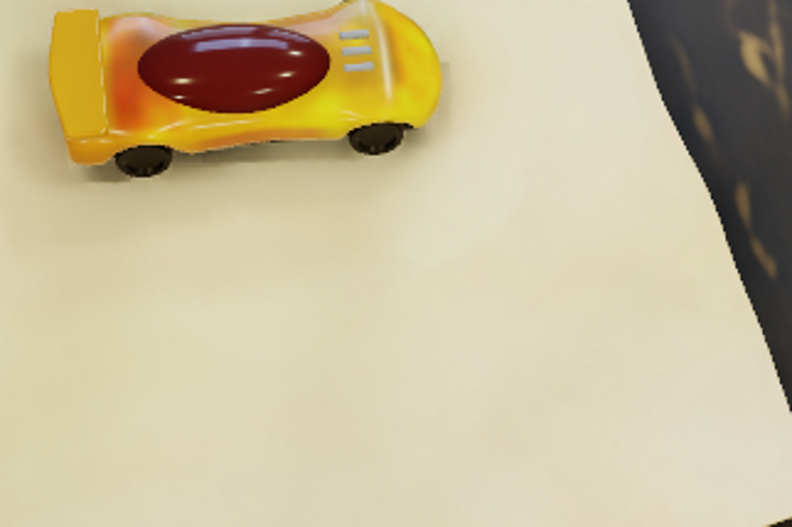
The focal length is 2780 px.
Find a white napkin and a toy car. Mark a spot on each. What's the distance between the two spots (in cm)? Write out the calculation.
White napkin: pixel (151, 483), depth ≈ 48.2 cm
Toy car: pixel (357, 72), depth ≈ 51.3 cm
Offset in the image plane ≈ 8.1 cm
Depth offset = 51.3 − 48.2 = 3.1 cm
Straight-line distance = √(offset in the image plane² + depth offset²) = √(8.1² + 3.1²) = 8.7 cm
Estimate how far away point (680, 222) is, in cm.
51.2
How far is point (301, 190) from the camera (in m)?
0.516
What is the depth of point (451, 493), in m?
0.484
